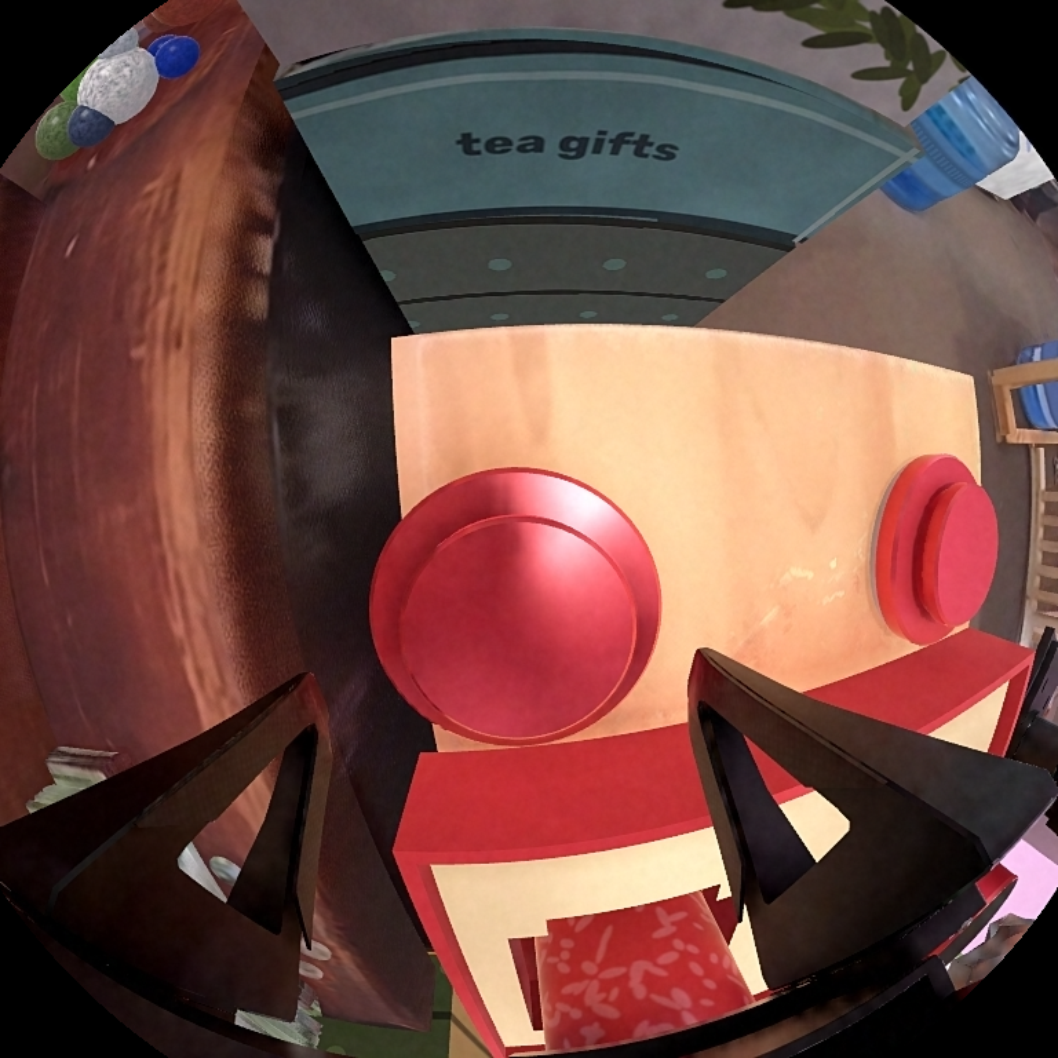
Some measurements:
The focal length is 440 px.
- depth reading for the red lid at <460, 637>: 4.7 inches
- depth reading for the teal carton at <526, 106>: 5.2 inches
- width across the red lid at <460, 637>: 3.7 inches
